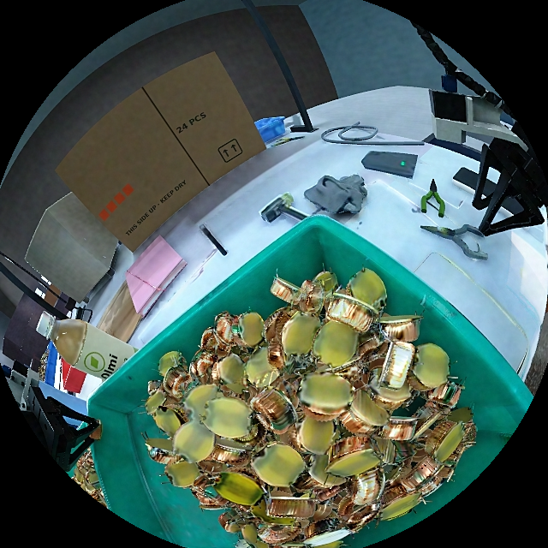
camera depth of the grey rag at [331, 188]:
285 millimetres
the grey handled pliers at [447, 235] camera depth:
179 millimetres
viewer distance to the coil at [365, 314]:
108 millimetres
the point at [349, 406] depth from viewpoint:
88 millimetres
